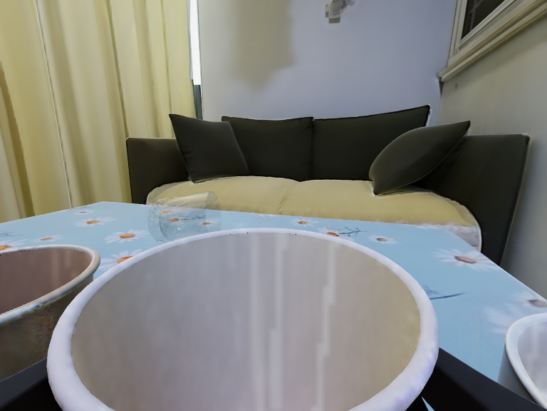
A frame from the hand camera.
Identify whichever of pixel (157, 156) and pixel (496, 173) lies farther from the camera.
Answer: pixel (157, 156)
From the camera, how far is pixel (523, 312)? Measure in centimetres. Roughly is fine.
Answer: 21 centimetres
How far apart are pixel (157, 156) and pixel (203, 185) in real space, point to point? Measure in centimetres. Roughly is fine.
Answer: 23 centimetres
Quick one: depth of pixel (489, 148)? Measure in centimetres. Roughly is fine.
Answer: 68 centimetres
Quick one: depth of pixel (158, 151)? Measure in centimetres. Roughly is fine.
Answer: 106 centimetres
